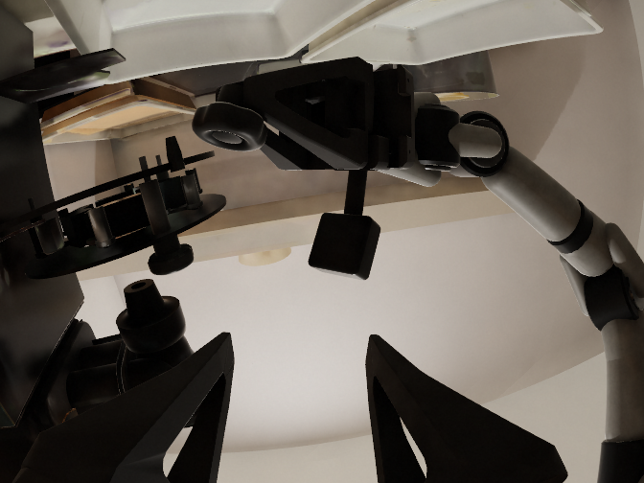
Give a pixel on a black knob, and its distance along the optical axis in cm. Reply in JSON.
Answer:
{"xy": [231, 127], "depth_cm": 13.2}

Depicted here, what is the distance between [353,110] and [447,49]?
0.58 metres

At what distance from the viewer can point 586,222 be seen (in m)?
0.29

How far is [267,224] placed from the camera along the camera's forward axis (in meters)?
0.96

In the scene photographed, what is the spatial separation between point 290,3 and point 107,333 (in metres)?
1.26

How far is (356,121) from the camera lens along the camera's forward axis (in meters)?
0.19

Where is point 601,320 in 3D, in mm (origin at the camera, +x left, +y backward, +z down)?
(-350, -312, 95)

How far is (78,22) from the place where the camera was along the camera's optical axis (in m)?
0.20

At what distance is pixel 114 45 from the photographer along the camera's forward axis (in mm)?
375

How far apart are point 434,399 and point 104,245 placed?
0.21 m

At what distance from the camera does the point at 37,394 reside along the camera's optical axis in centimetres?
20.6

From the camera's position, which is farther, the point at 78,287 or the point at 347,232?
the point at 78,287

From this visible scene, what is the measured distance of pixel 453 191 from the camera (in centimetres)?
103.5

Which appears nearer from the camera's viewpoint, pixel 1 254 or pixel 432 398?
pixel 432 398

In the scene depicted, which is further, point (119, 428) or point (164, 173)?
point (164, 173)

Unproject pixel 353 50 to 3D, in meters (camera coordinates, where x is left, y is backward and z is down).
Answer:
(-0.066, -0.597, -0.381)

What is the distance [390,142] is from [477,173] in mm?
135

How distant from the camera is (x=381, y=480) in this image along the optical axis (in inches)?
3.22
